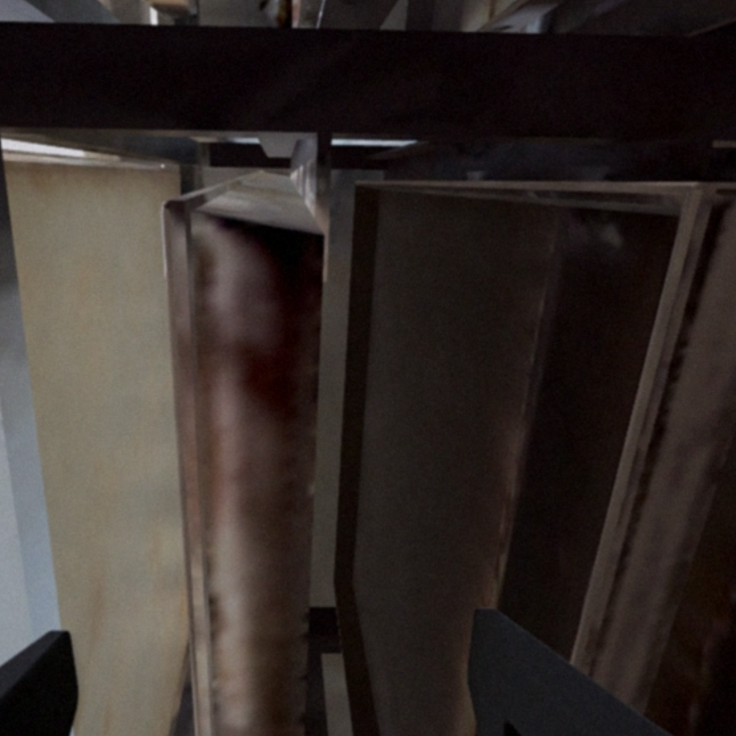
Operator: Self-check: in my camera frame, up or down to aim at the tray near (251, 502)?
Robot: Up from the camera's view.
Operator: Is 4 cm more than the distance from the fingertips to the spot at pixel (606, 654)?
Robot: no
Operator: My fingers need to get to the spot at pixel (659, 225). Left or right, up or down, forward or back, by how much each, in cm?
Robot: The move is 8.9 cm to the right, 5.9 cm up and 6.7 cm forward.
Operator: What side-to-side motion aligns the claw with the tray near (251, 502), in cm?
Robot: For the tray near (251, 502): 0.4 cm to the left.
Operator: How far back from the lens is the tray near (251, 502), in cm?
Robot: Close to 10.2 cm.
